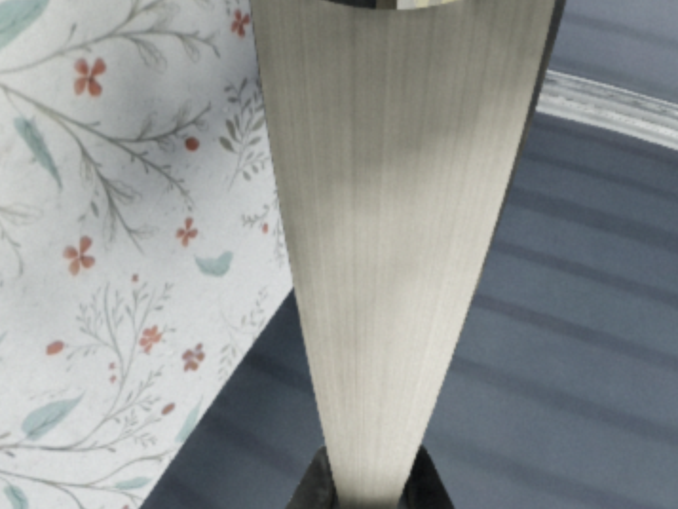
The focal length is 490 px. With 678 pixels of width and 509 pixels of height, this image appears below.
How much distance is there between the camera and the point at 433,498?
0.074m

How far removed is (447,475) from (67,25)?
11.76 inches

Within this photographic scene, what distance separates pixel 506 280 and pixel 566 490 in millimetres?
167

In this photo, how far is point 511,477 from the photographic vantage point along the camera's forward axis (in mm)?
267

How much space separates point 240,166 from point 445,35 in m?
0.214

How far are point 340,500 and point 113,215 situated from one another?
135mm

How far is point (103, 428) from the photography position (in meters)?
0.189

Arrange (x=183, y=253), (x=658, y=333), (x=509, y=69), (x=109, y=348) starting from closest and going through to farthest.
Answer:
(x=509, y=69) < (x=109, y=348) < (x=183, y=253) < (x=658, y=333)

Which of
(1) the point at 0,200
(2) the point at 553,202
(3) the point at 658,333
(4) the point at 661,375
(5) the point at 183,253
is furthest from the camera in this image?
(2) the point at 553,202

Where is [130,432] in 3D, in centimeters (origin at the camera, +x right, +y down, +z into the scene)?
(-9.8, 8.3, 20.5)

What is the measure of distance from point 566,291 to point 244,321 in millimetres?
240

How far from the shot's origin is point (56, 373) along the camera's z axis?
0.160m

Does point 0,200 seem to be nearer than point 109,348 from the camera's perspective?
Yes

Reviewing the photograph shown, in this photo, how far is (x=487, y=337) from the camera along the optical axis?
33.4 cm

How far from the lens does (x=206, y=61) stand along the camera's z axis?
0.181 m

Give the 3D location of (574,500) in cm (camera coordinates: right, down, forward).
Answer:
(14.1, 15.1, 24.7)

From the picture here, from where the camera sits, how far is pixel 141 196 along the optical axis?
0.577ft

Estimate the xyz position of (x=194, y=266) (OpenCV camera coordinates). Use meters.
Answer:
(-0.066, 0.006, 0.216)

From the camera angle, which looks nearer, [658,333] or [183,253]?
[183,253]

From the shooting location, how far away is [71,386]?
168mm

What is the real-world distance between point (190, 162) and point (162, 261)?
1.69 inches

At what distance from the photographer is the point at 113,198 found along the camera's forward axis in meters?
0.164

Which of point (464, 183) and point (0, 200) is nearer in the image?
point (464, 183)
